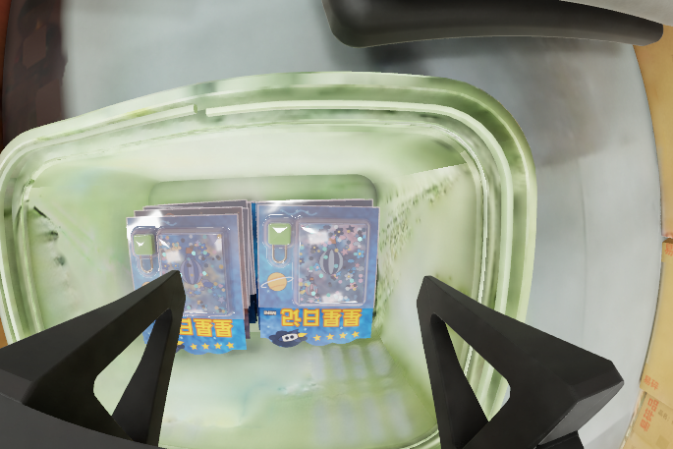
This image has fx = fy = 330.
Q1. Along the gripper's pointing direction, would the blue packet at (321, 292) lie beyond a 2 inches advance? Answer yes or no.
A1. Yes

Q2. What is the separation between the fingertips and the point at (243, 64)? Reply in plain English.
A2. approx 10.7 inches

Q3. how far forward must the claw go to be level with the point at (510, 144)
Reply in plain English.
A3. 1.8 inches.

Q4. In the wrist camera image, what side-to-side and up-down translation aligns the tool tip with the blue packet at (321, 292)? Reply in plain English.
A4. Translate 0.6 inches right and 3.8 inches down.

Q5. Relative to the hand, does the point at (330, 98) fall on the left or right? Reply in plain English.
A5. It's right for the point at (330, 98).

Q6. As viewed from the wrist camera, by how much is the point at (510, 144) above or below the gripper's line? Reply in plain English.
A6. Nudge it 1.7 inches up.

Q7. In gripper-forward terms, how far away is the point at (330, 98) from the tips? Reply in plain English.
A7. Roughly 2.6 inches ahead of the tips.

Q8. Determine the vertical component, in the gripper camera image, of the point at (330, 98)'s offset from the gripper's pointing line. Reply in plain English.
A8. A correction of 2.2 inches up.

